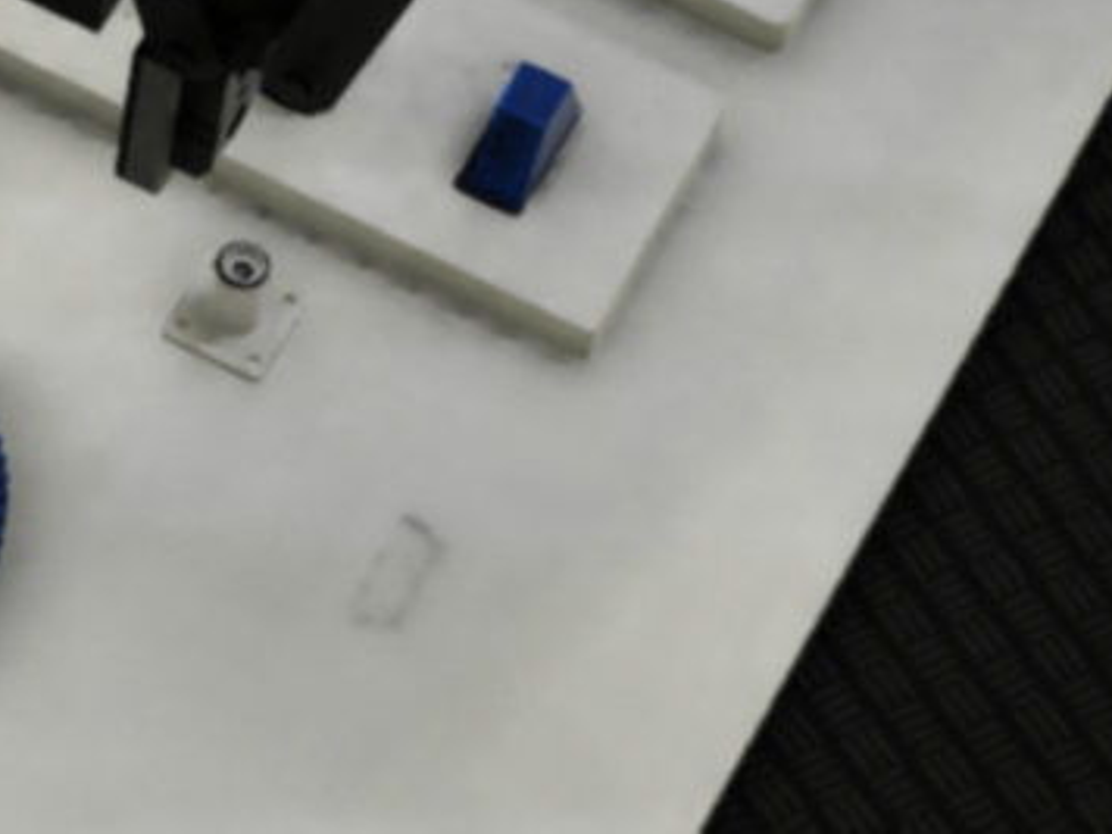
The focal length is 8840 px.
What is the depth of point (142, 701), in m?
1.331
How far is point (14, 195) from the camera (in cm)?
137.7
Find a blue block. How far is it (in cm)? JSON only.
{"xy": [504, 170], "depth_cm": 136.7}
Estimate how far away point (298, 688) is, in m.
1.333
